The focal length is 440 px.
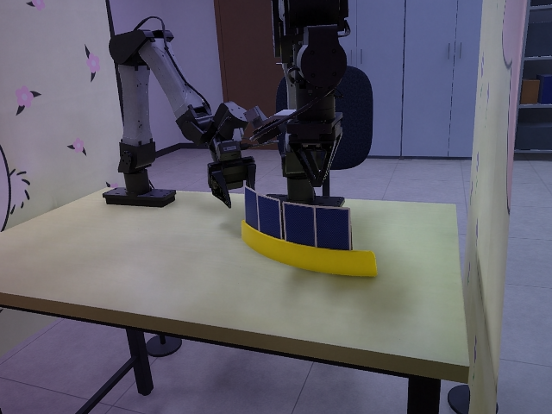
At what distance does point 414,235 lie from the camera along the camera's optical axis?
88.8cm

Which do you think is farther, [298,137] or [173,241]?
[173,241]

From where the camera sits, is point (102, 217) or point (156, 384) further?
point (156, 384)

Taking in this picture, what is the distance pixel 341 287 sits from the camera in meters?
0.711

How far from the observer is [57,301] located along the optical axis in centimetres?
72.6

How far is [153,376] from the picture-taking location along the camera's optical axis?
65.08 inches

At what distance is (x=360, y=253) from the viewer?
72.9cm

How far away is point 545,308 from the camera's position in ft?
6.281

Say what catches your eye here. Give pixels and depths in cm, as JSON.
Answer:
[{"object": "yellow card rack", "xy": [259, 241], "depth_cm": 84.3}]

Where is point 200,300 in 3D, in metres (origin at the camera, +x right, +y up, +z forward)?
(-0.119, -0.147, 0.699)

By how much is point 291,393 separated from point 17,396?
3.223ft

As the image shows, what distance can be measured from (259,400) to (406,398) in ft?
1.610

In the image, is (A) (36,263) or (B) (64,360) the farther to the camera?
(B) (64,360)

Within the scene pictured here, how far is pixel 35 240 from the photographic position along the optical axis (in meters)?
0.996

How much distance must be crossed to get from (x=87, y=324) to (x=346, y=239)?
1.679m

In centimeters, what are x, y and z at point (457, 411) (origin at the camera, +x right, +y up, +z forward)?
(56.7, -64.0, 139.0)

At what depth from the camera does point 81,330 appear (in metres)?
1.972

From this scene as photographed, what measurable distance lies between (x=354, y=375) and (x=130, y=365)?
77.2 centimetres
